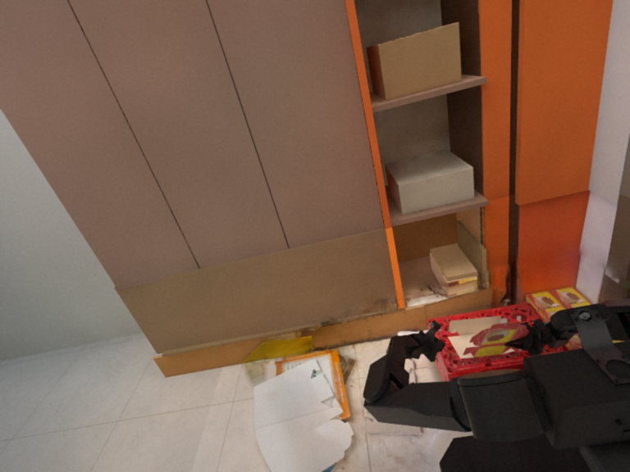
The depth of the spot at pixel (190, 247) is 1.5 m.
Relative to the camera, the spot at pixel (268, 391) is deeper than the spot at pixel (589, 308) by 0.9 m.
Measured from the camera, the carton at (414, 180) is 1.4 m away.
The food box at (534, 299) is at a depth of 1.6 m.
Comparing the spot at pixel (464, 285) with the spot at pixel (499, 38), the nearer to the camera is the spot at pixel (499, 38).
